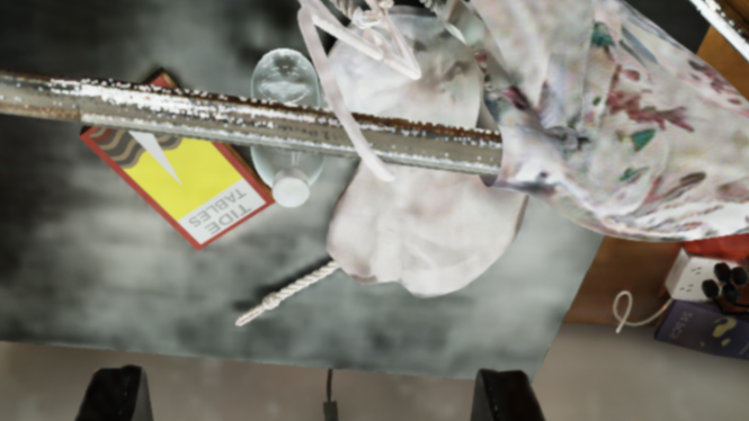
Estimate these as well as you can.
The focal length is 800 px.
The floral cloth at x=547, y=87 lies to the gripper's right.
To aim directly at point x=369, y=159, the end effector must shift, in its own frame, down.
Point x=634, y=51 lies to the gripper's right.
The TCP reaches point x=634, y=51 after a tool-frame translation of 6.4 inches to the right, 0.8 inches down and 12.1 inches forward.
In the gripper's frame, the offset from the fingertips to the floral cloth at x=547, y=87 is 4.3 inches to the right, 1.0 inches down and 10.3 inches forward.
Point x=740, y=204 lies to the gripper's right.
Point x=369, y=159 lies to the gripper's right.
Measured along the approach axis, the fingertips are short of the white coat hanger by 12.4 inches.
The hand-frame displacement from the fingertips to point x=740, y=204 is 7.8 inches to the right, 2.8 inches down and 9.3 inches forward.
